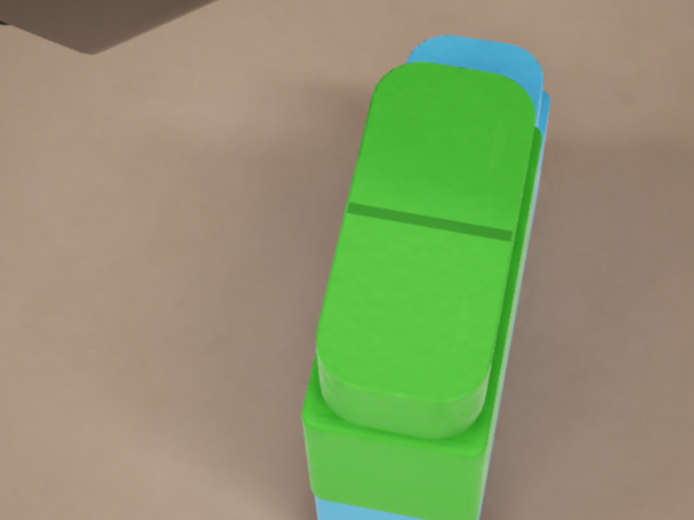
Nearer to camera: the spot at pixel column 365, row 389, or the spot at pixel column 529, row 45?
the spot at pixel column 365, row 389
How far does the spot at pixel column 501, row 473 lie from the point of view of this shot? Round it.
32 cm
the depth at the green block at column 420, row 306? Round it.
24 cm
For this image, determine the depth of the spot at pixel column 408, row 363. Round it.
23 cm
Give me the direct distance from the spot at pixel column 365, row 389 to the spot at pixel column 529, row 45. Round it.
16 cm
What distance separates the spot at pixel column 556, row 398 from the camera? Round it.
33 cm
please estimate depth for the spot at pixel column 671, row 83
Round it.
36 cm
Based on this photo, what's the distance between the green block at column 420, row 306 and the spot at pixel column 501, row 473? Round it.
10 cm
